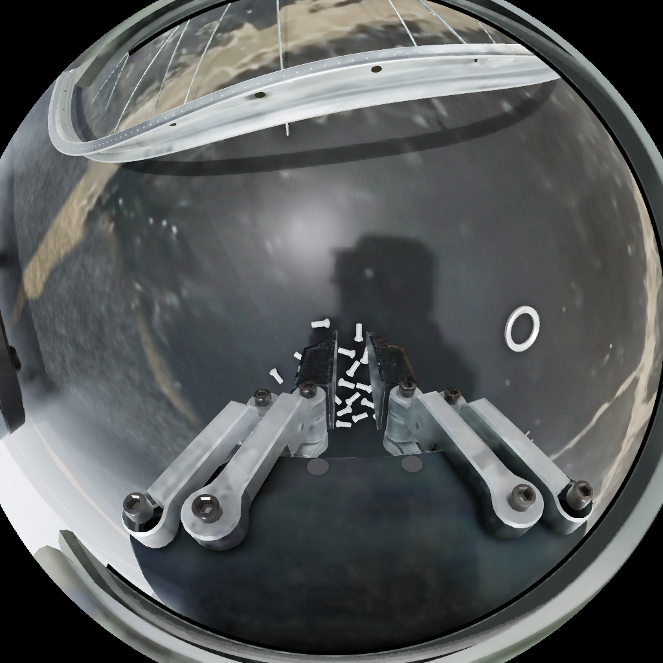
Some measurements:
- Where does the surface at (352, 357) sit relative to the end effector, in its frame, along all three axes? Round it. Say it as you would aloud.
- zero centimetres right / three centimetres down / three centimetres forward
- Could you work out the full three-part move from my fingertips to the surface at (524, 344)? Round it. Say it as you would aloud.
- fifteen centimetres right / two centimetres down / four centimetres forward
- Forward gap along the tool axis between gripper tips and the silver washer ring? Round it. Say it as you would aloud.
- four centimetres
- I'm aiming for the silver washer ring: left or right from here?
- right
